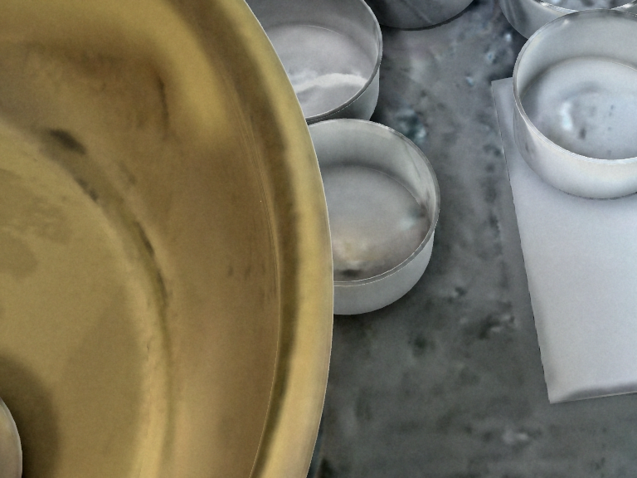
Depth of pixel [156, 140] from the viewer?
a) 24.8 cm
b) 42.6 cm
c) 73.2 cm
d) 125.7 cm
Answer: a
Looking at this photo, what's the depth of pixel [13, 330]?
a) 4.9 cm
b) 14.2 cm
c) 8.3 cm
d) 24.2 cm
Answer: d
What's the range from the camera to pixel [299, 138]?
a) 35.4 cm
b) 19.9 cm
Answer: b
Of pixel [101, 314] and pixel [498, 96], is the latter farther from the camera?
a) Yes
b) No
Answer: a
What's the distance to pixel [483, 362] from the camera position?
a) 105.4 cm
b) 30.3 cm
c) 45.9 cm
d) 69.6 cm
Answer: b
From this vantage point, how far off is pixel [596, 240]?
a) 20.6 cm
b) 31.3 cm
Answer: b
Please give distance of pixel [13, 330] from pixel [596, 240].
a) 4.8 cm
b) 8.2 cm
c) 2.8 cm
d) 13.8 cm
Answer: d
